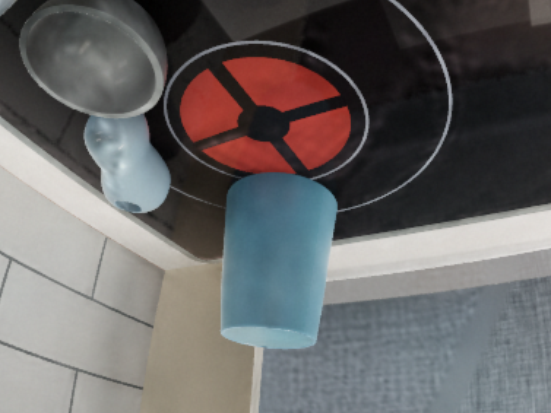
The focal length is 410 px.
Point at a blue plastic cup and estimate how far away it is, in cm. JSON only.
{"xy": [272, 221], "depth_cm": 13.0}
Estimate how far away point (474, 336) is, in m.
0.261
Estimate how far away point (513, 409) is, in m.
0.225
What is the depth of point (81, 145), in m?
0.125
